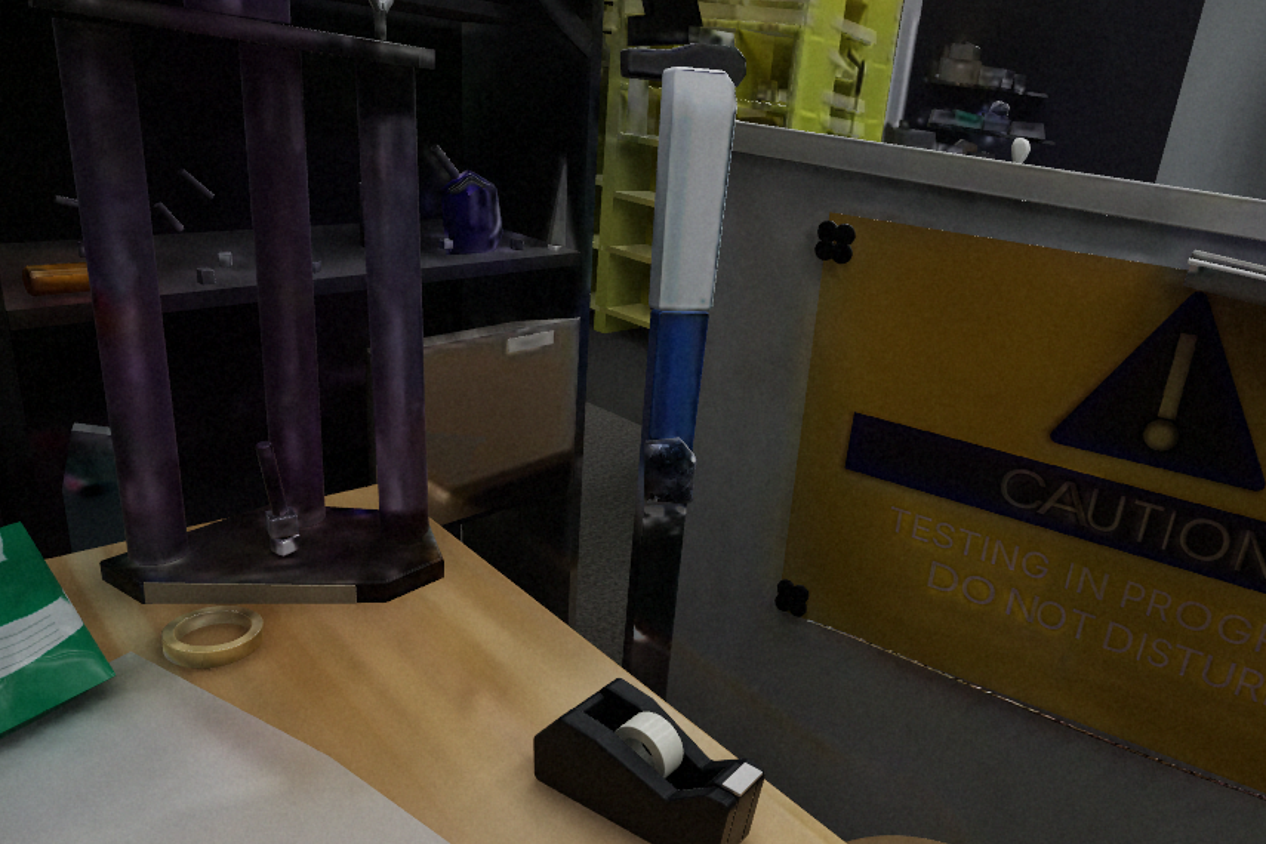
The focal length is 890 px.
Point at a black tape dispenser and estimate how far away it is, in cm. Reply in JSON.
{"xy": [667, 773], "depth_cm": 54.4}
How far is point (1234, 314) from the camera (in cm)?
97.5
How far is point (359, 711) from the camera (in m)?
0.622
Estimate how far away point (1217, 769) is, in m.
1.110
